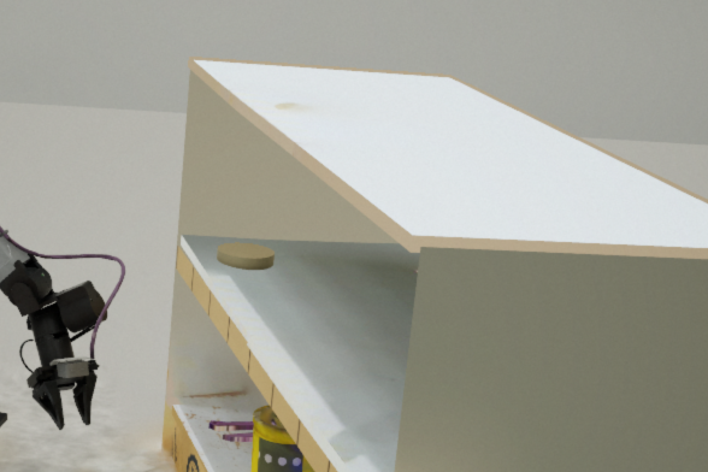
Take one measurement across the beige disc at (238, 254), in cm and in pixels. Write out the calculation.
Real size ≈ 9.9 cm
Edge pixels: (216, 253), (274, 258)
Apparent size = √((274 − 216)² + (258 − 253)²) = 58 px
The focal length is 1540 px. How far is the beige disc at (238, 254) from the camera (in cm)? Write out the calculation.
Distance from the camera = focal length × real size ÷ apparent size = 1540 × 9.9 ÷ 58 = 262.9 cm
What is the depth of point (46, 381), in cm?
253.6
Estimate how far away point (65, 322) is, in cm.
255.3
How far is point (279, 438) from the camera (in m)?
2.465
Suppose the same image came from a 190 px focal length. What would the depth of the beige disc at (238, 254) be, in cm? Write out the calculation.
Distance from the camera = focal length × real size ÷ apparent size = 190 × 9.9 ÷ 58 = 32.4 cm
